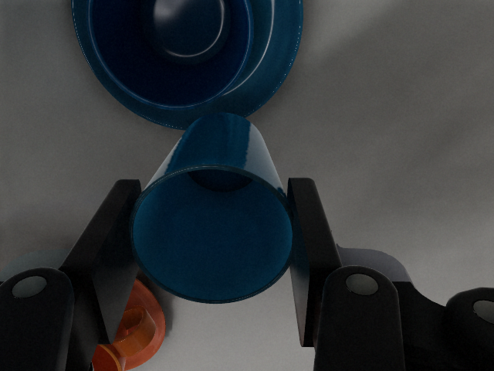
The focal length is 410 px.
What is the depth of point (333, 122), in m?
0.204
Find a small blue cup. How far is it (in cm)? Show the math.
Position in the image: (204, 255)
Endpoints: (170, 292), (269, 153)
Apparent size = sqrt((269 - 170)**2 + (292 - 153)**2) = 171 px
Actual size ~ 4.6 cm
Depth = focal length * actual size / apparent size = 410 * 4.6 / 171 = 11.0 cm
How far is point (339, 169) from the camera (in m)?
0.216
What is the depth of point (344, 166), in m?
0.216
